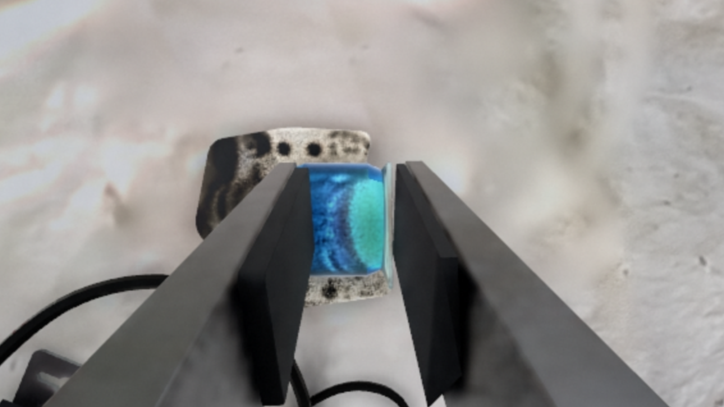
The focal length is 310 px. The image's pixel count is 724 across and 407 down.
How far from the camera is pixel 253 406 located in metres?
0.040

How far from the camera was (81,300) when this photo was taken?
0.101 m

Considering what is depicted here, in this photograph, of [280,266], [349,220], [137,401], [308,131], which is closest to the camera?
[137,401]

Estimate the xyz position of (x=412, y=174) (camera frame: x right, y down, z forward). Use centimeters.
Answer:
(1.1, -0.6, 6.5)

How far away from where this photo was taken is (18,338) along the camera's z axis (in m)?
0.096

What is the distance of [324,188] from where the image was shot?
0.082 m

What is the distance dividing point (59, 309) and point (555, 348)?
0.137 m

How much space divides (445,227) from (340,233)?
41mm

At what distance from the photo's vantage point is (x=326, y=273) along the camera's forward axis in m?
0.088

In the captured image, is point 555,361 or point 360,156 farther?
point 360,156

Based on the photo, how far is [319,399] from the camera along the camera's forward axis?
0.427 feet

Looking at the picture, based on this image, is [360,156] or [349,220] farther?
[360,156]

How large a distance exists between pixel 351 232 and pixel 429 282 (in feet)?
0.133

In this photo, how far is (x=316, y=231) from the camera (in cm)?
8.0

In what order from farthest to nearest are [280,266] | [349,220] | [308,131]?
[308,131] > [349,220] > [280,266]

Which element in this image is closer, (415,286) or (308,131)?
(415,286)

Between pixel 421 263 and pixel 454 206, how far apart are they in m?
0.011

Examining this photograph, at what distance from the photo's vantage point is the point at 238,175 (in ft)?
0.343

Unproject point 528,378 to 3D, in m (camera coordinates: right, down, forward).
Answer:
(0.012, 0.013, 0.023)

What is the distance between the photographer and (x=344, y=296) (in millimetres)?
109

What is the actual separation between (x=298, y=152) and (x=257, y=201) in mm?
57

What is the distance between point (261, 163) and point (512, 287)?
9.1 cm

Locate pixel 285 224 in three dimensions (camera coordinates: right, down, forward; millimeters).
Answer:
(-11, 3, 46)
